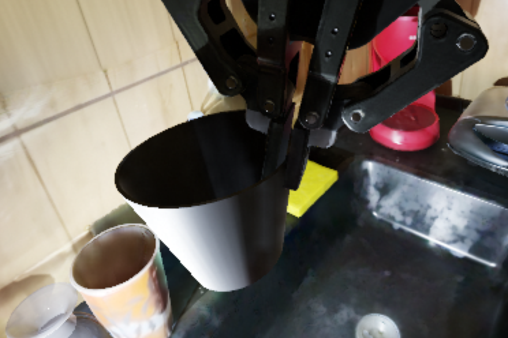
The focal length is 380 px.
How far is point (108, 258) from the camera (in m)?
0.414
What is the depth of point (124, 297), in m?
0.353
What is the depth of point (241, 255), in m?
0.187
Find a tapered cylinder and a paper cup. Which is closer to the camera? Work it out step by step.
Tapered cylinder: at (238, 209), depth ≈ 16.5 cm
Paper cup: at (123, 260), depth ≈ 42.6 cm
Comparison: 16.5 < 42.6
Answer: tapered cylinder
